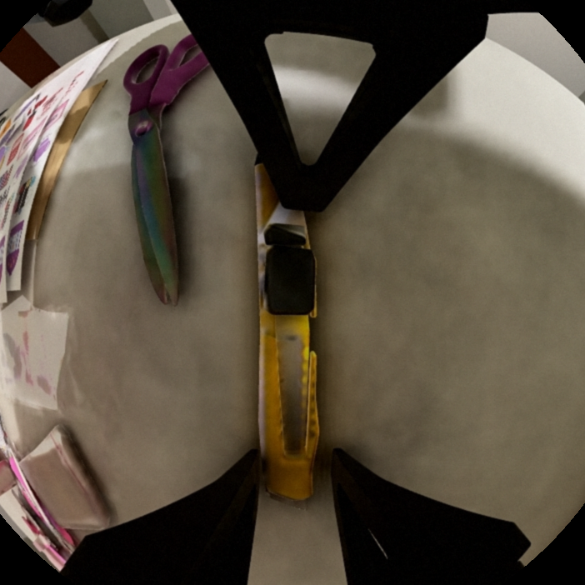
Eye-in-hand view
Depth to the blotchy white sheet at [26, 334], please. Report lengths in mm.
101 millimeters
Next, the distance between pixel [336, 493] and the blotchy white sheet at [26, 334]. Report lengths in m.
0.200 meters
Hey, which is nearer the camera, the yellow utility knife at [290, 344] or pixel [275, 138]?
pixel [275, 138]
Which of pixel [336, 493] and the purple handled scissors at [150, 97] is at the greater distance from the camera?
the purple handled scissors at [150, 97]
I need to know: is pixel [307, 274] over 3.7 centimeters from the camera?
yes
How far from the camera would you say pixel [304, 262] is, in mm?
83 millimeters
